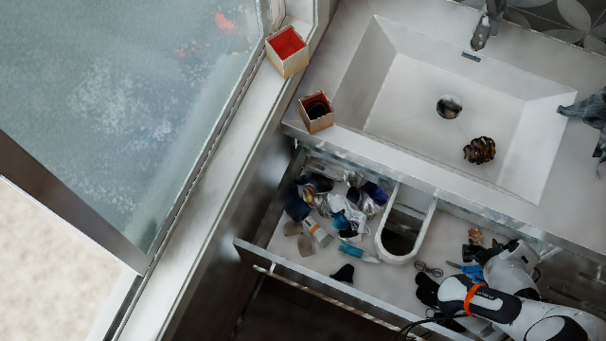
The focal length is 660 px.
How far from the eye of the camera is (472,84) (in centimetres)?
180.3

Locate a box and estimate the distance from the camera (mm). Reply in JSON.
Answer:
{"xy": [290, 62], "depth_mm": 1481}

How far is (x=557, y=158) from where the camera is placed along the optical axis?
5.256 ft

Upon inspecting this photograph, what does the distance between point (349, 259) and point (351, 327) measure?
0.637 metres

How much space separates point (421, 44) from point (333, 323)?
107.9cm

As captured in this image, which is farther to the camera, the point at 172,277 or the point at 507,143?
the point at 507,143

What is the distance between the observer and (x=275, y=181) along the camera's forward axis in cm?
190.2

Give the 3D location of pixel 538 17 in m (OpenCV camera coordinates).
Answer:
(0.592, -0.385, 1.663)

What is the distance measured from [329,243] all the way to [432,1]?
0.704 metres

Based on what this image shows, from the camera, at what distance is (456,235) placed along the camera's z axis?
1.807m

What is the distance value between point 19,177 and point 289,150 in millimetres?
1171

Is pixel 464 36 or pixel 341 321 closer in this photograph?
pixel 464 36

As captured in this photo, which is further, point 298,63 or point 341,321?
point 341,321

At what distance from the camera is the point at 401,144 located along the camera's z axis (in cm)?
175.0

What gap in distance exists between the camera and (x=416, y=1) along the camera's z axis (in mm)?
1751

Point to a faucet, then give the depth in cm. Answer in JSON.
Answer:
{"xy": [494, 21], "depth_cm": 155.6}

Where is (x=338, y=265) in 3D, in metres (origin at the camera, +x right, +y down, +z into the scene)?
(0.096, 0.257, 1.787)

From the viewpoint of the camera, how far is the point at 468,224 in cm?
181.6

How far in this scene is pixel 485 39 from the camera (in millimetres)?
1592
